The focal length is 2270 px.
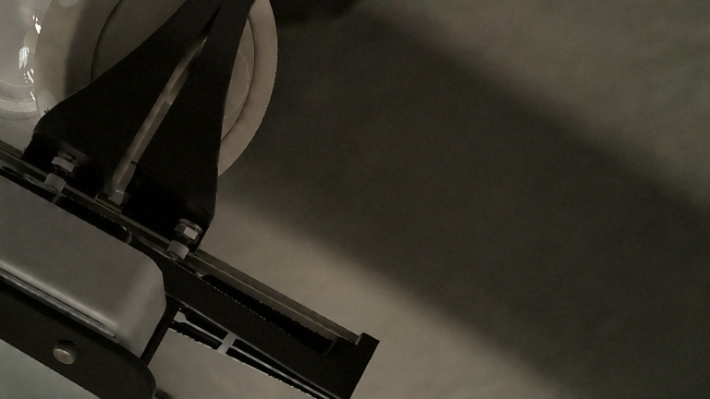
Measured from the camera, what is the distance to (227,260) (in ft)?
2.444

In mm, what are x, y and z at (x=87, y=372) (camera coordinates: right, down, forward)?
(-63, 41, 530)

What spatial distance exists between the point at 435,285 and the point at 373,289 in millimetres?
21

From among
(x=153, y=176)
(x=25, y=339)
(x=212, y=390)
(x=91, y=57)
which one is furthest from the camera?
(x=212, y=390)

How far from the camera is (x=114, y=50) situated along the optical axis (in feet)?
2.122

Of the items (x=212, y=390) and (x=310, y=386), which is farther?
(x=212, y=390)

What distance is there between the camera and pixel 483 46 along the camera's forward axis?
75.0 cm

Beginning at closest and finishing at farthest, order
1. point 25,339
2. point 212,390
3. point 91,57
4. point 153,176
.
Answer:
point 25,339 < point 153,176 < point 91,57 < point 212,390

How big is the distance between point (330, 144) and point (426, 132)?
0.032 metres

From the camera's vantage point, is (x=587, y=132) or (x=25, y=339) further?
(x=587, y=132)

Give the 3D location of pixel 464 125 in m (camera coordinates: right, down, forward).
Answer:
(0.036, -0.025, 0.749)

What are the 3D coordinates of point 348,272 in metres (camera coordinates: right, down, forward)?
(-0.002, 0.024, 0.747)

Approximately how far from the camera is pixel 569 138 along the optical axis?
75.1 cm

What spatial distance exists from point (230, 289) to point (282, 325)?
17 mm

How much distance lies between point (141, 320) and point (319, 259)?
0.728 feet

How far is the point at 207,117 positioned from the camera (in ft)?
1.990

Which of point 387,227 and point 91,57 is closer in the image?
point 91,57

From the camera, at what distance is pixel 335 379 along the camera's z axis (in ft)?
1.988

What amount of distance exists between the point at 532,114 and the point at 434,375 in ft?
0.302

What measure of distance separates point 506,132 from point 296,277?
0.084 meters

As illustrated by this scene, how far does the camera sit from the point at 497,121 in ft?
2.460

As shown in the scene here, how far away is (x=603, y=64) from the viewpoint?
75.2 centimetres

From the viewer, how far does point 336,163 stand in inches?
29.41
